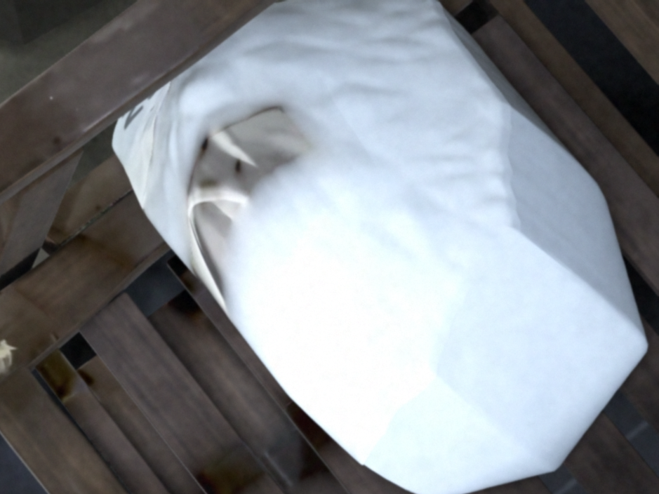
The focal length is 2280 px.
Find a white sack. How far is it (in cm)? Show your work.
Pixel: (478, 243)
Endpoints: (258, 357), (547, 127)
Apparent size = √((547 − 258)² + (357 − 127)²) = 369 px
Physical size ≈ 27.8 cm
Distance = focal length × physical size / apparent size = 2280 × 27.8 / 369 = 171.8 cm
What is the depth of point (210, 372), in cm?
172.0
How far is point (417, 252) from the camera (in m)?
1.61
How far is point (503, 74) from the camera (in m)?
1.76
